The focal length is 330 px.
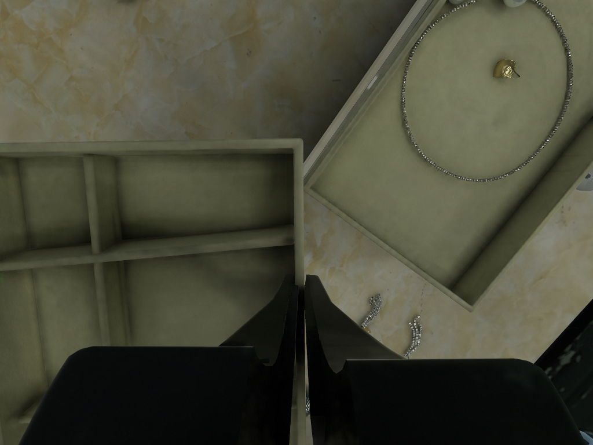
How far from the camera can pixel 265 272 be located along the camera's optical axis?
0.504 feet

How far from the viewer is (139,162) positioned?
5.82 inches

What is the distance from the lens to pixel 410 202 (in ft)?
0.720

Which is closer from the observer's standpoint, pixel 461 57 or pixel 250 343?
pixel 250 343

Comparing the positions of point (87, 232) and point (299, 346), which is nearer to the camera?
point (299, 346)

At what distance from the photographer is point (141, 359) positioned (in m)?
0.032

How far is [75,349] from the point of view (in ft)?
0.529

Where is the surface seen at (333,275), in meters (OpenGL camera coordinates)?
(0.038, -0.054, -0.339)

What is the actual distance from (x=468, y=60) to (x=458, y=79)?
0.012 metres

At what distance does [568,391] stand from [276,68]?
476mm

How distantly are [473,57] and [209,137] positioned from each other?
0.219 meters

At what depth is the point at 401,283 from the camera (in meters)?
0.344

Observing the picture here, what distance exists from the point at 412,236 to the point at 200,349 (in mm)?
210

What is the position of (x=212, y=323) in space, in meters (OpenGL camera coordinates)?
(-0.040, -0.048, -0.158)

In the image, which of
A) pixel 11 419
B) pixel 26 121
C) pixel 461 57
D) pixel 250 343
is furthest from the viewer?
pixel 26 121

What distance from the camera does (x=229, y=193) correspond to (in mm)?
149

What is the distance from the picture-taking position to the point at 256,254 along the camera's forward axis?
153 mm

